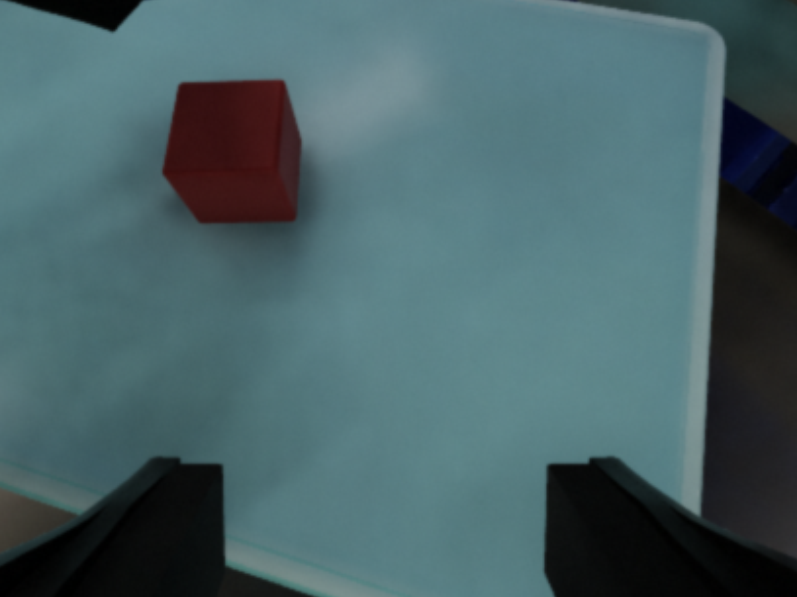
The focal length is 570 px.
Measure how far the red cube seen at x=234, y=126 is from the gripper's fingertips. Answer in cm. Digits only.

10.9

What forward distance along the approach axis separates the fingertips from pixel x=228, y=363 in cm? Digits only.

6.8

Relative to my gripper, is pixel x=47, y=316 on the left or the right?

left

gripper cam: up or down to line up with pixel x=47, y=316?

up

Lateral shift needed to align the end effector with pixel x=228, y=363 in cm?

4.6 to the left

how far forward must the claw go to be level with pixel x=47, y=316
Answer in cm. Digits only.

7.8

